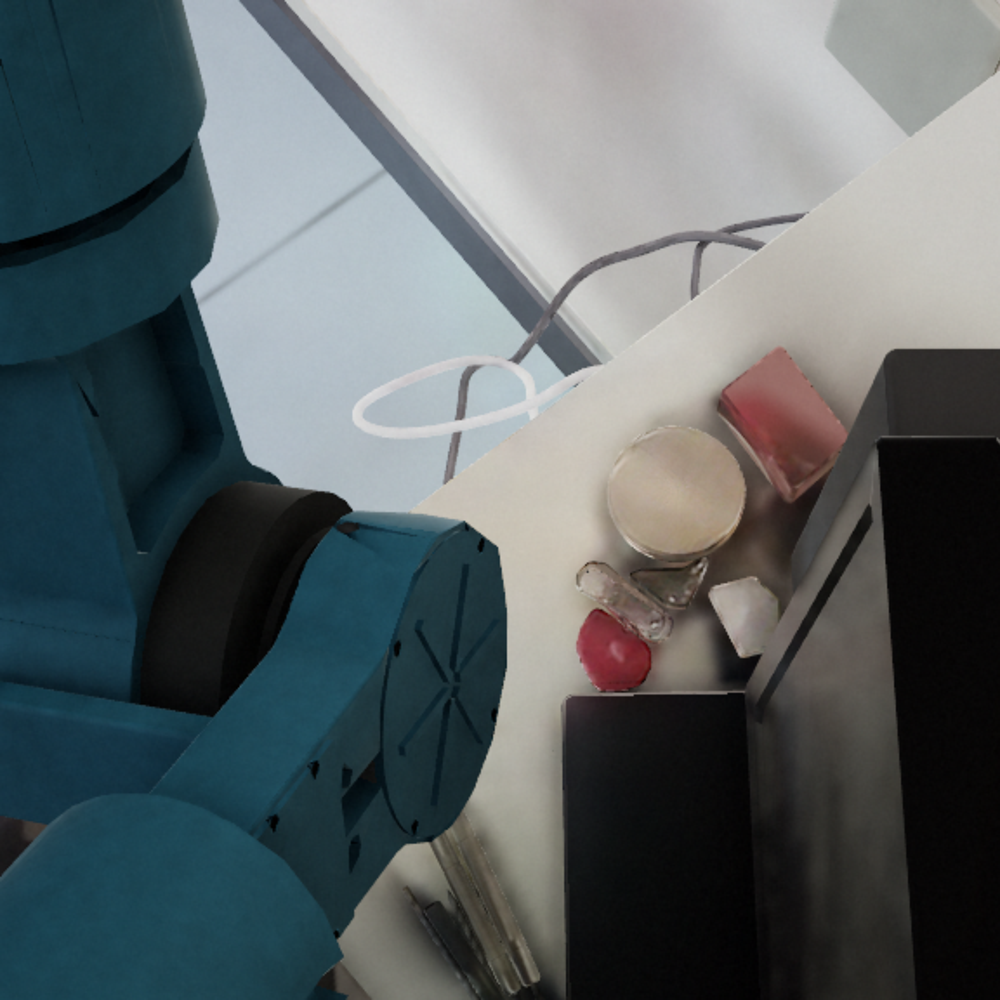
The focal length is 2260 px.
Does the red rounded blob surpass 0.045 m in width?
No.
I'd like the distance from the camera to the red rounded blob.
0.742 m.
